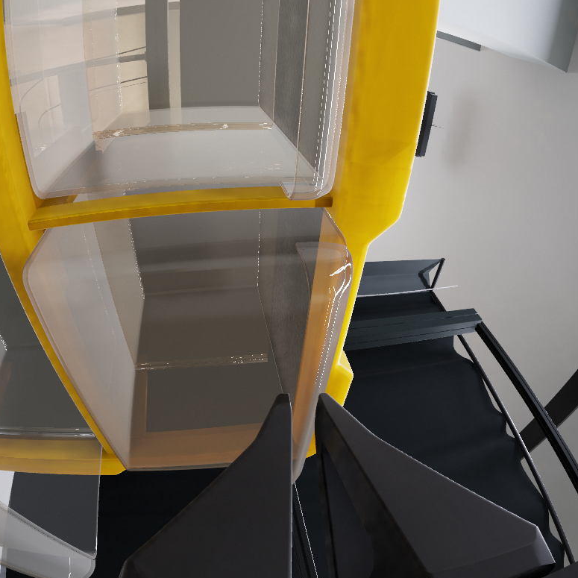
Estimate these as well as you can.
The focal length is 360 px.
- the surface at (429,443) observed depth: 1234 mm
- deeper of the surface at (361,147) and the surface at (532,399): The surface at (532,399)
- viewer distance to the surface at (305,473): 1122 mm
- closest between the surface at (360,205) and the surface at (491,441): The surface at (360,205)
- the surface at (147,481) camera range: 1049 mm
